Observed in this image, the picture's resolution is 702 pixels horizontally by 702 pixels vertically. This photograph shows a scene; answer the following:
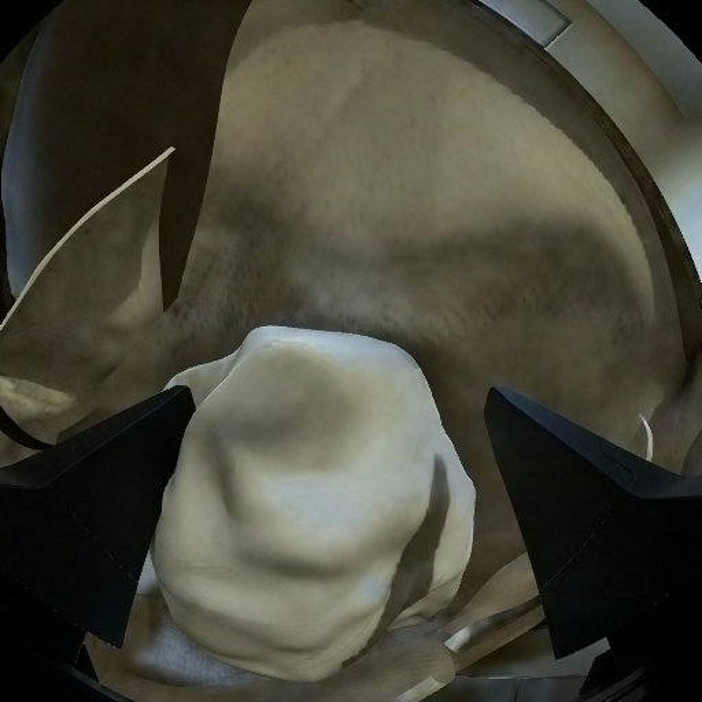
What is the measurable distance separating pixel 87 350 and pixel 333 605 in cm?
12.0

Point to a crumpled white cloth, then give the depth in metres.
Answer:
[296,525], 0.059 metres

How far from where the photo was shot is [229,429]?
6.2cm

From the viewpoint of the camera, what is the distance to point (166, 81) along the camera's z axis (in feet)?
0.308

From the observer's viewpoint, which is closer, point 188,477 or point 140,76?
point 188,477

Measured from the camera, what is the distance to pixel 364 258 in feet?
0.268

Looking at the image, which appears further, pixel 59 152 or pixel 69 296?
pixel 59 152

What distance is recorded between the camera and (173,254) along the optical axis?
154 mm

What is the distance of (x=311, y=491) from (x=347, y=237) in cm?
6.4

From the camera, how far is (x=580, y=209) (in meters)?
0.071

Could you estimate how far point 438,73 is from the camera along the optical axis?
0.066 metres

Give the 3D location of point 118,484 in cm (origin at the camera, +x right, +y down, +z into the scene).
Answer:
(-5.0, 2.9, 5.0)

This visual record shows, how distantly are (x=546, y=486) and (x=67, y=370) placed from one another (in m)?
0.157

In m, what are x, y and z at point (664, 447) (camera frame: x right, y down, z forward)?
(0.155, 0.048, 0.093)

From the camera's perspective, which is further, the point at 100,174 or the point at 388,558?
the point at 100,174

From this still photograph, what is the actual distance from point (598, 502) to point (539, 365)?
78 mm

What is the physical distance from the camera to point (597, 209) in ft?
0.233

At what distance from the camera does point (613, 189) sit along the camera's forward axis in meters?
0.070
